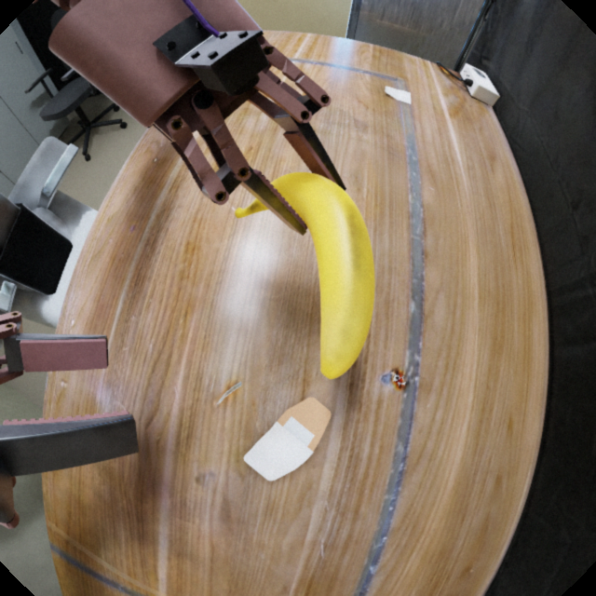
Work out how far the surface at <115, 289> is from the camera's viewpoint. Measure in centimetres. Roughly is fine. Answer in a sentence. I'd say 30 centimeters.
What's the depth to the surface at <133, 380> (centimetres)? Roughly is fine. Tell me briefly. 27 centimeters from the camera.
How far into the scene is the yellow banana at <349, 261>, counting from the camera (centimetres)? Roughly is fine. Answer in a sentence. It's 15 centimeters away.
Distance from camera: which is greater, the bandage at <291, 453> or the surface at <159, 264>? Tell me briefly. The surface at <159, 264>, I'd say.
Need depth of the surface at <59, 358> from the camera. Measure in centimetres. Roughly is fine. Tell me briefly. Somewhere near 11 centimeters.
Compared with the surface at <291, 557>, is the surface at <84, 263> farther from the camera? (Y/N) Y
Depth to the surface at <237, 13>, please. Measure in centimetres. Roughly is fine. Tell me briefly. 8 centimeters from the camera.
